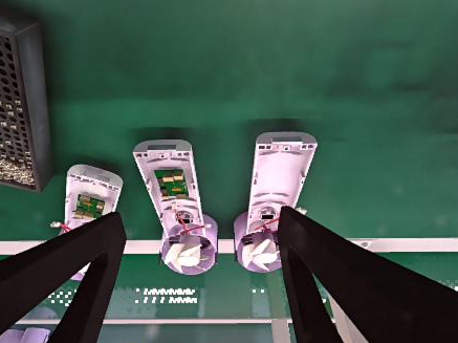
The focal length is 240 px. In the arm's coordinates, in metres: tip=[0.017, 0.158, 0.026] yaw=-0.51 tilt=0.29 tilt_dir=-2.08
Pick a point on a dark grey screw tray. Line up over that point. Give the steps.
Dark grey screw tray: at (7, 82)
Where the gripper would land: (209, 90)
Error right in the picture ≈ -0.124 m
Error up in the picture ≈ 0.009 m
Picture right, in the arm's axes = (cos(yaw), sin(yaw)) = (cos(-0.51), sin(-0.51)) = (0.873, -0.488)
Picture up, in the arm's axes = (-sin(yaw), cos(yaw)) = (0.488, 0.873)
Move = error right × picture right + error up × picture up = -0.124 × (0.873, -0.488) + 0.009 × (0.488, 0.873) = (-0.104, 0.068) m
Goal = tip + move = (0.017, 0.158) + (-0.104, 0.068) = (-0.087, 0.226) m
Distance to move = √((-0.104)² + 0.068²) = 0.124 m
Lined up before moving (within 0.02 m)? 0.124 ≥ 0.02, so no
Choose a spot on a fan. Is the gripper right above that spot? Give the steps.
Fan: at (289, 169)
Where the gripper would land: (209, 90)
Error right in the picture ≈ 0.064 m
Error up in the picture ≈ -0.058 m
Picture right, in the arm's axes = (cos(yaw), sin(yaw)) = (cos(-0.51), sin(-0.51)) = (0.873, -0.488)
Picture up, in the arm's axes = (-sin(yaw), cos(yaw)) = (0.488, 0.873)
Move = error right × picture right + error up × picture up = 0.064 × (0.873, -0.488) + (-0.058) × (0.488, 0.873) = (0.028, -0.082) m
Goal = tip + move = (0.017, 0.158) + (0.028, -0.082) = (0.045, 0.076) m
Distance to move = √(0.028² + (-0.082)²) = 0.087 m
Lined up (within 0.02 m)? 0.087 ≥ 0.02, so no
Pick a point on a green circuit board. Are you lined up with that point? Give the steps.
Green circuit board: at (172, 187)
Where the gripper would land: (209, 90)
Error right in the picture ≈ -0.034 m
Error up in the picture ≈ -0.075 m
Picture right, in the arm's axes = (cos(yaw), sin(yaw)) = (cos(-0.51), sin(-0.51)) = (0.873, -0.488)
Picture up, in the arm's axes = (-sin(yaw), cos(yaw)) = (0.488, 0.873)
Move = error right × picture right + error up × picture up = -0.034 × (0.873, -0.488) + (-0.075) × (0.488, 0.873) = (-0.066, -0.049) m
Goal = tip + move = (0.017, 0.158) + (-0.066, -0.049) = (-0.049, 0.109) m
Distance to move = √((-0.066)² + (-0.049)²) = 0.082 m
Lined up (within 0.02 m)? 0.082 ≥ 0.02, so no
